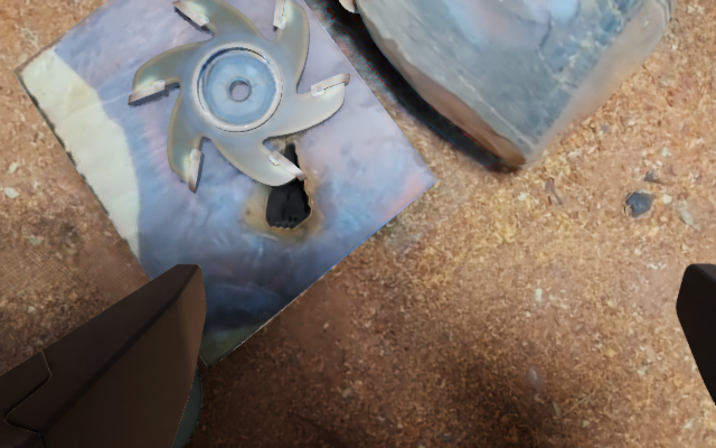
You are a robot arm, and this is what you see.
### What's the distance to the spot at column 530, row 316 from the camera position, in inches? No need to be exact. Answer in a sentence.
It's about 18 inches away.

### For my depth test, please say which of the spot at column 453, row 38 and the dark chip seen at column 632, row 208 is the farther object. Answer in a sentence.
The dark chip seen at column 632, row 208 is the more distant one.

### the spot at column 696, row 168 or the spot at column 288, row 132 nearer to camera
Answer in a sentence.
The spot at column 288, row 132 is closer.

